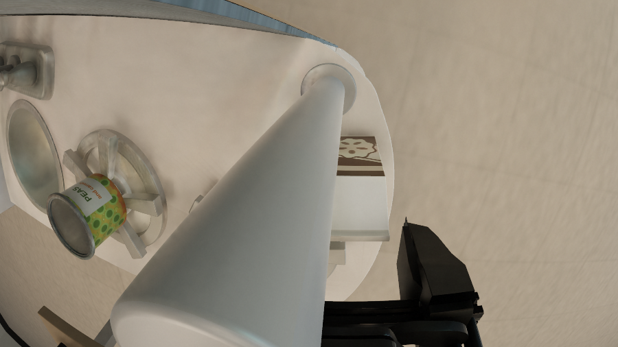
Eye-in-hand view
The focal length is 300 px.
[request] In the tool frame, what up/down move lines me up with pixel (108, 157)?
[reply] Down by 1.7 cm
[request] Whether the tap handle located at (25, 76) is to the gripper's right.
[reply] No
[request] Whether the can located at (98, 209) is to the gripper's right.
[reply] No
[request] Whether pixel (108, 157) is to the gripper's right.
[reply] No
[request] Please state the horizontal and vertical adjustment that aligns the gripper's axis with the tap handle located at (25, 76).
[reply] Left by 33.5 cm, then up by 6.9 cm
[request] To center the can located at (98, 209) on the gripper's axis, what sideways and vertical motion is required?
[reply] Left by 20.9 cm, then down by 4.6 cm
